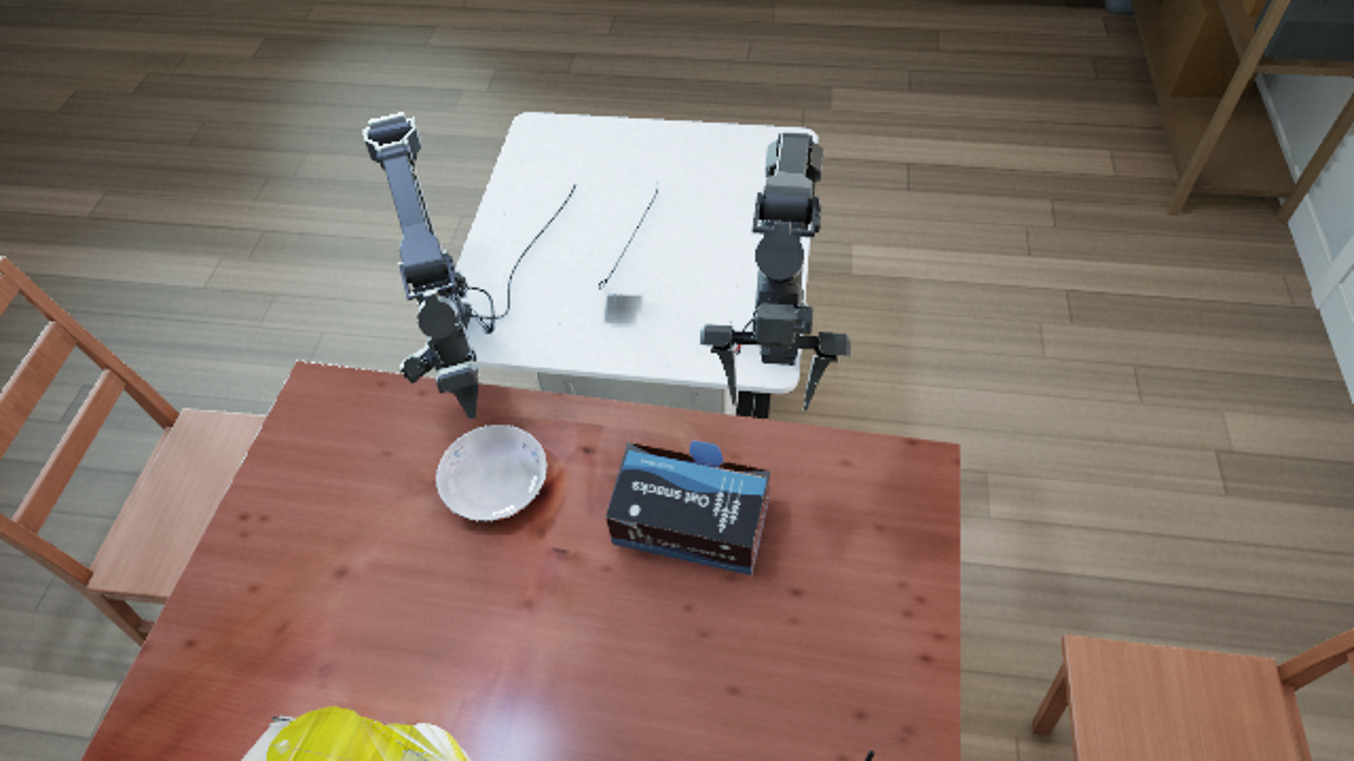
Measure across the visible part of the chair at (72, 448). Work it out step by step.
Actual size ≈ 40.9 cm
Edge pixels: (12, 547), (124, 363)
Apparent size = sqrt((124 - 12)^2 + (547 - 363)^2) = 215 px
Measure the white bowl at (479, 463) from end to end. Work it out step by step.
Actual size ≈ 17.3 cm
Edge pixels: (438, 472), (545, 472)
Apparent size = 545 - 438 = 107 px
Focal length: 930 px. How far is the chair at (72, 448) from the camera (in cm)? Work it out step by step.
Depth = focal length * actual size / apparent size = 930 * 40.9 / 215 = 176.9 cm
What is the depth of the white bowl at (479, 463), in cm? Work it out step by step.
Depth = focal length * actual size / apparent size = 930 * 17.3 / 107 = 150.4 cm
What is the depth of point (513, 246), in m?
1.86
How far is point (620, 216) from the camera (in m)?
1.90
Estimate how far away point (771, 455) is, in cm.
154.3
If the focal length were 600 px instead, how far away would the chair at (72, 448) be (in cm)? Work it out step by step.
Depth = focal length * actual size / apparent size = 600 * 40.9 / 215 = 114.1 cm
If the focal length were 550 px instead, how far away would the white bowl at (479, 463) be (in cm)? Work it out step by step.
Depth = focal length * actual size / apparent size = 550 * 17.3 / 107 = 88.9 cm
